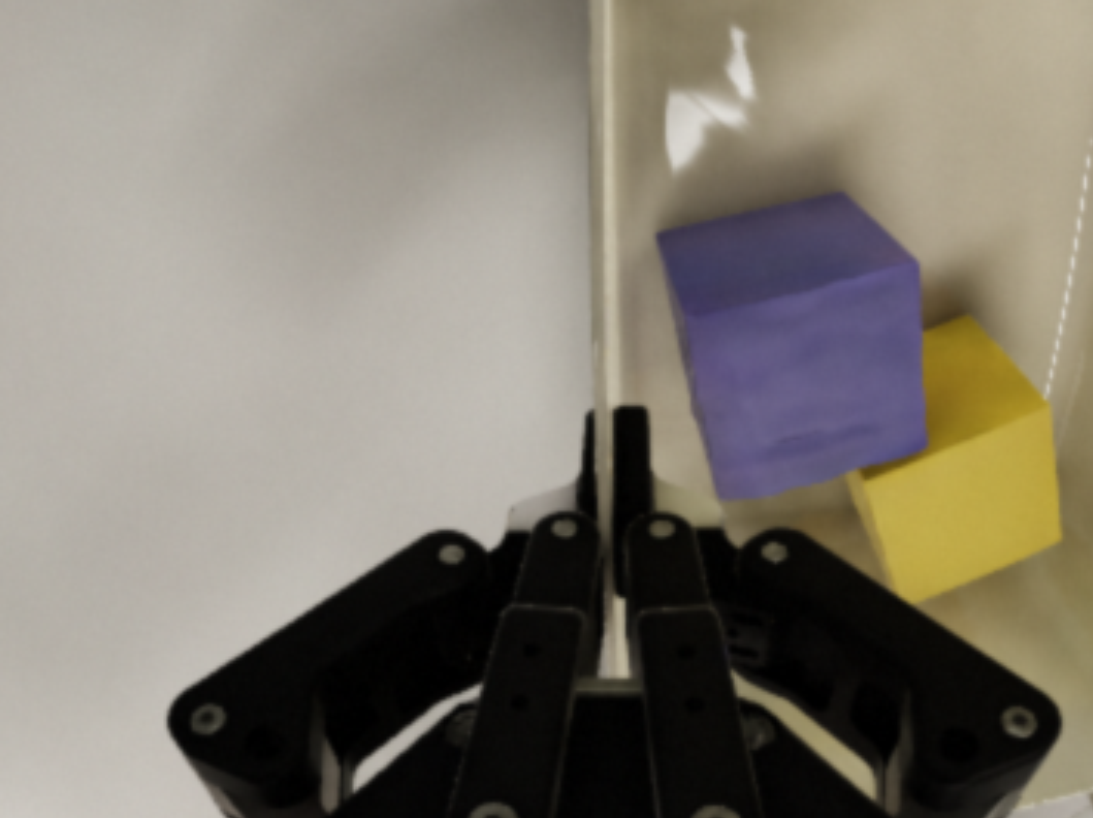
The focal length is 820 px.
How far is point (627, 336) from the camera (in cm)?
25.6
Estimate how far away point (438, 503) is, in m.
0.313
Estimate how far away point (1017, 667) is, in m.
0.246
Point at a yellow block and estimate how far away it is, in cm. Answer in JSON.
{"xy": [945, 540], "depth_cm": 23.5}
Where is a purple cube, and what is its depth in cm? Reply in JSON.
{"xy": [753, 317], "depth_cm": 19.6}
